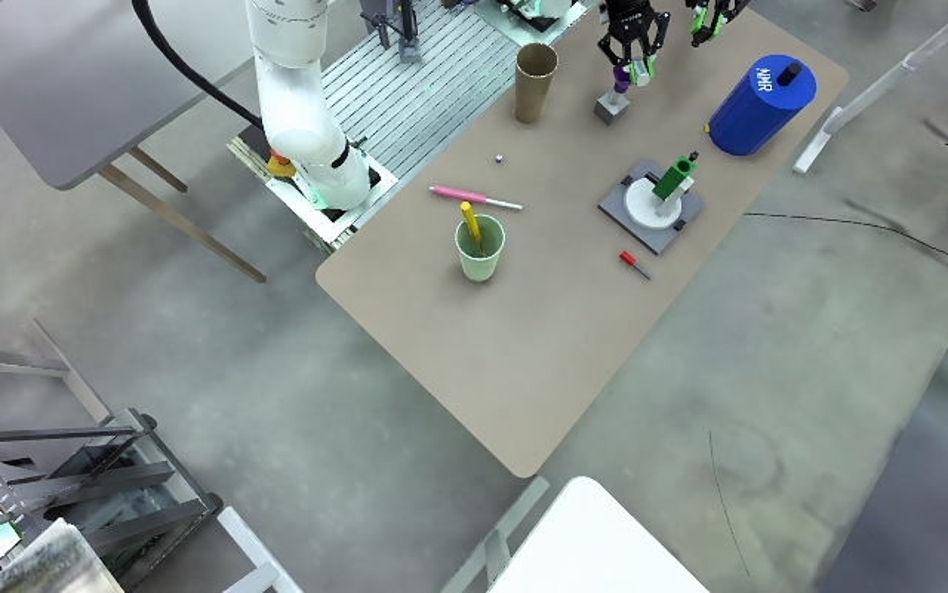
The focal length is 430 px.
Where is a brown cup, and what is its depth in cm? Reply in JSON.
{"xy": [532, 68], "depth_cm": 95.6}
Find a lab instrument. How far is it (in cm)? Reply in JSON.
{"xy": [652, 194], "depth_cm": 95.4}
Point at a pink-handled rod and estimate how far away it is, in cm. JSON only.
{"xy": [467, 197], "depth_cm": 95.9}
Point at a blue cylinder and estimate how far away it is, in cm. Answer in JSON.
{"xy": [748, 116], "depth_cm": 90.7}
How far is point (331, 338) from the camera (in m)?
1.784
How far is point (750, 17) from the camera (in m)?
1.123
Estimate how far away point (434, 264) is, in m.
0.932
